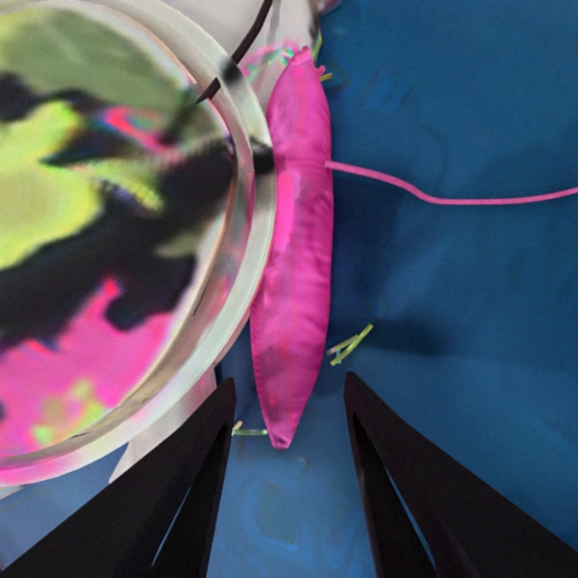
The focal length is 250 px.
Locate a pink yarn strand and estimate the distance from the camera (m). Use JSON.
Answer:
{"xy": [366, 173], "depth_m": 0.095}

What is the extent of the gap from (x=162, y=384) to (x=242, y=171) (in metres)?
0.098

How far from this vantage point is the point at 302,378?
0.324ft

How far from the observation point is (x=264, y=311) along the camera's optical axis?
0.318ft

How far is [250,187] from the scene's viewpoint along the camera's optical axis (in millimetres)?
113

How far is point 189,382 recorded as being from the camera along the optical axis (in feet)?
0.267

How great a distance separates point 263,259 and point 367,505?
0.084m

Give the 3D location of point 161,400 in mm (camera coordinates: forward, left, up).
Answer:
(83, 43, -37)

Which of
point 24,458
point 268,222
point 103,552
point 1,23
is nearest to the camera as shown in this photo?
point 103,552

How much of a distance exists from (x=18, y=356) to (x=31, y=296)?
2.7 cm

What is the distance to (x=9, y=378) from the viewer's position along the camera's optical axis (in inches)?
3.84

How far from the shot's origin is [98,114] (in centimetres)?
9.8

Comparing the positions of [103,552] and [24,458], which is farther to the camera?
[24,458]

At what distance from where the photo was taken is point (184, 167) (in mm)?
82

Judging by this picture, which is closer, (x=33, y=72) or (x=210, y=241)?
(x=210, y=241)

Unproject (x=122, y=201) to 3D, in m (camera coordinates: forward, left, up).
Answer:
(0.082, 0.056, 0.029)

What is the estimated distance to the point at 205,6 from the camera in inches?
4.33
